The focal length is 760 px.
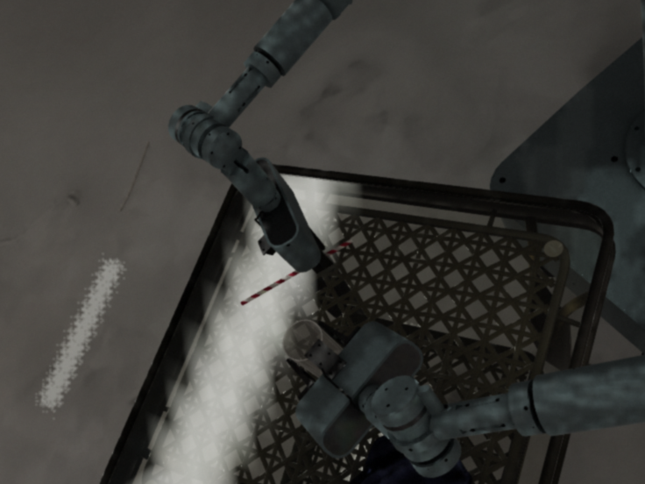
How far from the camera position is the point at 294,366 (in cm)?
100.8

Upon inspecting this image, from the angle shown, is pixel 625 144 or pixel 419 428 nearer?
pixel 419 428

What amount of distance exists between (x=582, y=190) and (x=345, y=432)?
2.497ft

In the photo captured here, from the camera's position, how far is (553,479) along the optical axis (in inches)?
38.22

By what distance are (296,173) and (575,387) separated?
742 mm

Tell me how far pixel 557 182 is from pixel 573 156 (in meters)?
0.061

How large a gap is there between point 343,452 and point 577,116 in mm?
901

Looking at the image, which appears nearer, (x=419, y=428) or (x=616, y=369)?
(x=616, y=369)

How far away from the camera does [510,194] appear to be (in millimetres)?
1114

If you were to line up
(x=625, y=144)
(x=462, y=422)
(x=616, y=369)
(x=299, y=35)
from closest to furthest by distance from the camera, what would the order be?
(x=616, y=369) < (x=462, y=422) < (x=299, y=35) < (x=625, y=144)

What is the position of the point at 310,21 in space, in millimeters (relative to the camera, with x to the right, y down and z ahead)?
(-15, -278, 963)

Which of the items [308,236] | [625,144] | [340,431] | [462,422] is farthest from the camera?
[625,144]

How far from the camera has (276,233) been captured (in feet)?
3.330

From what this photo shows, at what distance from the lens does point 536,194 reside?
143.7 centimetres

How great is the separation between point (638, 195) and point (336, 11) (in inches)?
27.08

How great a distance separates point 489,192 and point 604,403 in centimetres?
54.4

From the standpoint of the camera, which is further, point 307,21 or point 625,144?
point 625,144

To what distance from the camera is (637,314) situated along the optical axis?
49.89 inches

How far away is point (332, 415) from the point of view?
0.866m

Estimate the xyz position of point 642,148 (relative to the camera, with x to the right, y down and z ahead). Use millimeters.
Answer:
(571, -167, 1385)

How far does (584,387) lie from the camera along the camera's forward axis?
2.084ft

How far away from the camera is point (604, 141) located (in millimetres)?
1433

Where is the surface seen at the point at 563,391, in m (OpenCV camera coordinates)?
(0.201, 0.124, 0.644)
